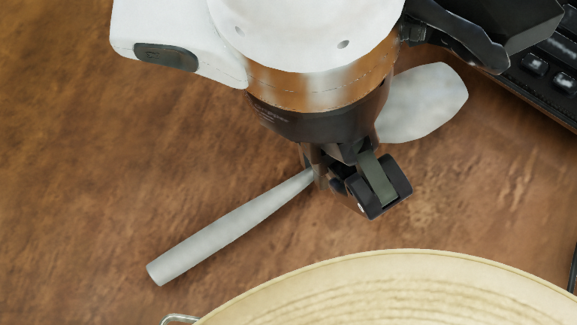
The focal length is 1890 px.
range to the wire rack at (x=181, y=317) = 0.796 m
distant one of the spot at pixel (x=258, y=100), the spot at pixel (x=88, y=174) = the spot at pixel (x=88, y=174)
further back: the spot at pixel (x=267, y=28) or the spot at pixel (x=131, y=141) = the spot at pixel (x=131, y=141)
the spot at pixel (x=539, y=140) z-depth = 1.050 m
